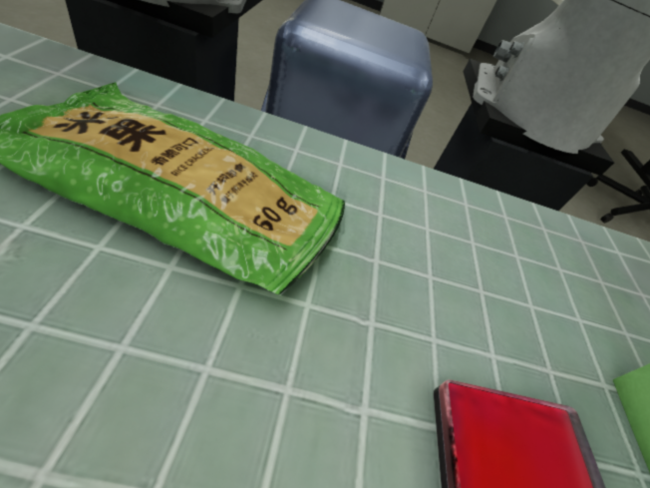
Input: What distance is the point at (601,435) from the camera at?
Output: Approx. 18.8 cm.
Input: For this photo, is the point at (348,285) or the point at (555,101) closer to the camera?
Output: The point at (348,285).
Input: The point at (101,8) to the point at (601,435), how far?
Output: Approx. 56.9 cm.
Input: Give the depth of the point at (141,188) relative to the camera.
Output: Approx. 19.6 cm.
